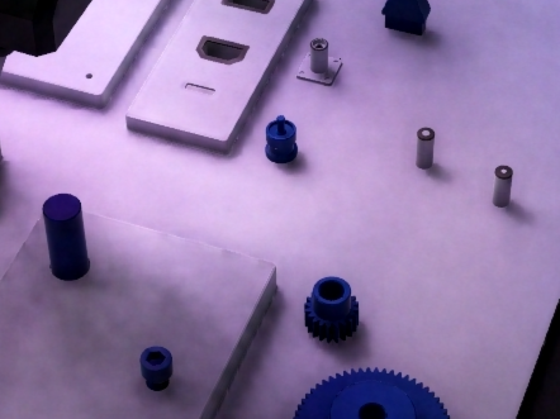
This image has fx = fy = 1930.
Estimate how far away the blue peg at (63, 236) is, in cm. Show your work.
Real span ≈ 1.6 cm
Edge pixels: (47, 239), (84, 234)
Span in the image = √((84 − 47)² + (239 − 234)²) = 37 px
Distance = focal length × real span ÷ span in the image = 1930 × 1.6 ÷ 37 = 83.5 cm
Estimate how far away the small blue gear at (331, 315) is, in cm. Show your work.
Real span ≈ 2.6 cm
Edge pixels: (331, 276), (331, 340)
Span in the image = 340 − 276 = 64 px
Distance = focal length × real span ÷ span in the image = 1930 × 2.6 ÷ 64 = 78.4 cm
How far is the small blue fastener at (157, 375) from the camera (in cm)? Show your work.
Real span ≈ 1.9 cm
Edge pixels: (154, 346), (159, 391)
Span in the image = √((159 − 154)² + (391 − 346)²) = 45 px
Distance = focal length × real span ÷ span in the image = 1930 × 1.9 ÷ 45 = 81.5 cm
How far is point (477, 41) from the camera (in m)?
0.909
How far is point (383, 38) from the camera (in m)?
0.914
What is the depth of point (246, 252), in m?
0.826
